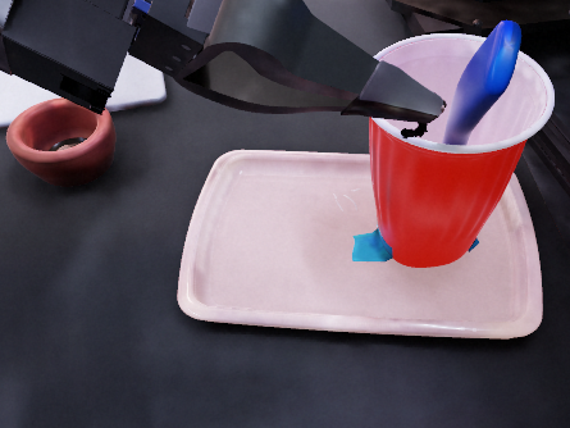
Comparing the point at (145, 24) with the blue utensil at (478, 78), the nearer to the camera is the point at (145, 24).
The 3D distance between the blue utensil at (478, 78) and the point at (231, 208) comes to 8.5in.
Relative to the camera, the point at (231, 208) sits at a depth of 15.0in.
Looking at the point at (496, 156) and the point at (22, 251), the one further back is the point at (22, 251).
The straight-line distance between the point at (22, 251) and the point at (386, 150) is 9.7in.
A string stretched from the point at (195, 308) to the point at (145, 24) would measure 7.8in.
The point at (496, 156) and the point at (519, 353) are 4.6in apart.
